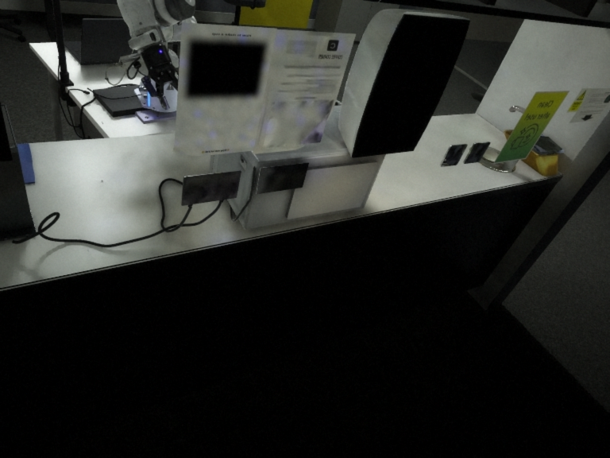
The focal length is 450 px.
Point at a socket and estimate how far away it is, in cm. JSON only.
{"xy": [230, 181], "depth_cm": 111.7}
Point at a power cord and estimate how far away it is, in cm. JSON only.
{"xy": [45, 237], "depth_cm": 109.1}
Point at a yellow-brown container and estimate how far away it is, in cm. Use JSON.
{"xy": [542, 163], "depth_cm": 204.4}
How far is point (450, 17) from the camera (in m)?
1.19
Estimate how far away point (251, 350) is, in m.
1.75
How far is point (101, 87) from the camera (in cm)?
201.4
